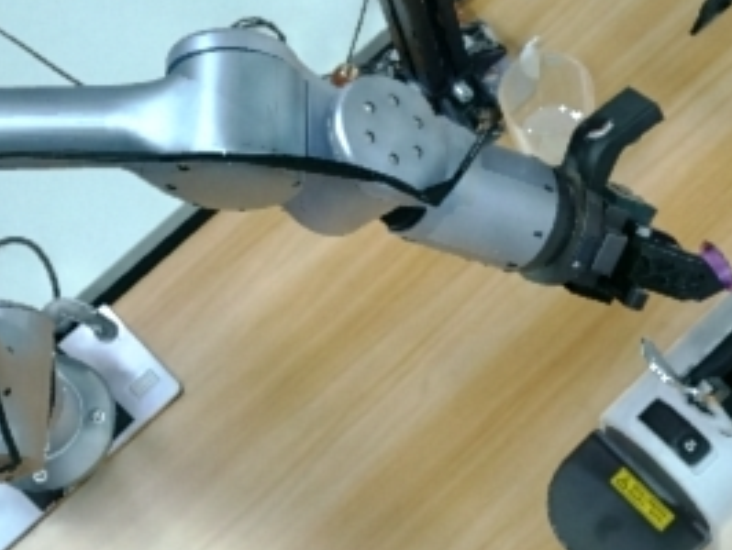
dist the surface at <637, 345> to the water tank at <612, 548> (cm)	25
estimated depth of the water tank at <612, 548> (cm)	104
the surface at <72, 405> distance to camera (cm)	127
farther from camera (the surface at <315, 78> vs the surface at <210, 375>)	surface at <210, 375>
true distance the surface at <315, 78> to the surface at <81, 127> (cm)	12
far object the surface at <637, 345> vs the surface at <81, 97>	surface at <637, 345>
